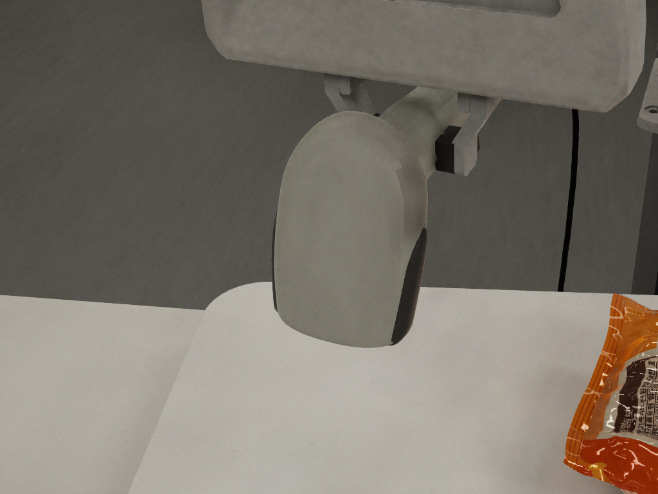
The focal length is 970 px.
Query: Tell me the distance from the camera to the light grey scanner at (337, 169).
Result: 39.9 cm
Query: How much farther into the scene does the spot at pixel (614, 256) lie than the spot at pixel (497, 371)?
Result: 141.7 cm
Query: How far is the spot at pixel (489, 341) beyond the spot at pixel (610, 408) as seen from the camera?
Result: 13.3 cm
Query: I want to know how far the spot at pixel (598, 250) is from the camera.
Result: 204.6 cm
